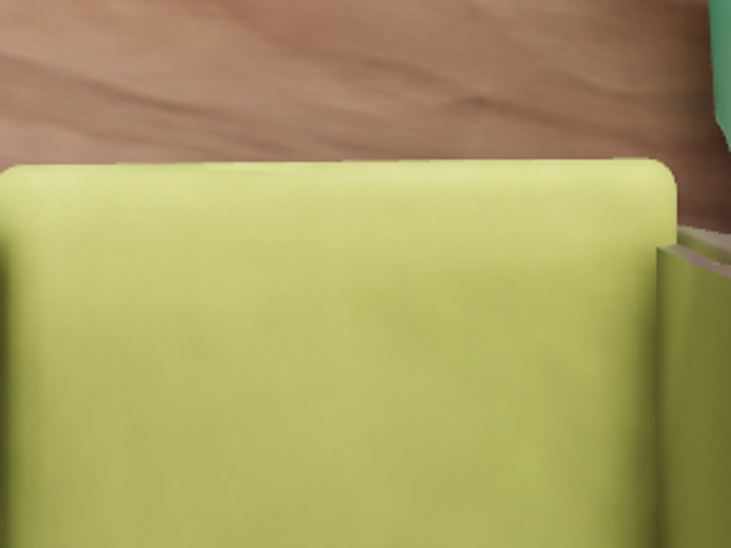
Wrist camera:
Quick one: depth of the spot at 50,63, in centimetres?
18.9 centimetres.

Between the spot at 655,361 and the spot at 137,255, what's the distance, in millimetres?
22 millimetres.

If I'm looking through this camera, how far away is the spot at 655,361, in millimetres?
81 millimetres.

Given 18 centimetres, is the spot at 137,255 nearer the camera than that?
Yes.

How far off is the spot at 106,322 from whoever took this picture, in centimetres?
8.1 centimetres.

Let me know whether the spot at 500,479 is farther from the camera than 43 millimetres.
Yes.

